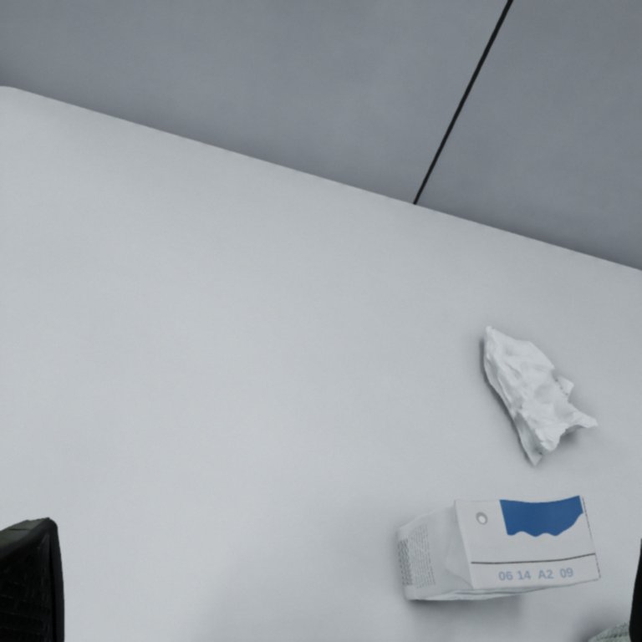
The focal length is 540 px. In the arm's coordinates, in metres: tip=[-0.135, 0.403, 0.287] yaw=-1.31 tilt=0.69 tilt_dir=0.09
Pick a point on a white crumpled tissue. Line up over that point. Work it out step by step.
White crumpled tissue: at (504, 360)
Going straight down, the gripper lands at: (266, 597)
Offset right in the image ≈ 0.157 m
Offset up in the image ≈ 0.147 m
Image right, in the arm's axes = (cos(yaw), sin(yaw)) = (cos(-1.31), sin(-1.31)) = (0.258, -0.966)
Image up, in the arm's axes = (-sin(yaw), cos(yaw)) = (0.966, 0.258)
Move = offset right · image right + offset up · image up = 0.157 · (0.258, -0.966) + 0.147 · (0.966, 0.258) = (0.183, -0.114) m
New position = tip + move = (-0.135, 0.403) + (0.183, -0.114) = (0.048, 0.289) m
Distance to move = √(0.183² + (-0.114)²) = 0.216 m
Lined up before the move (within 0.02 m)? 0.216 ≥ 0.02, so no
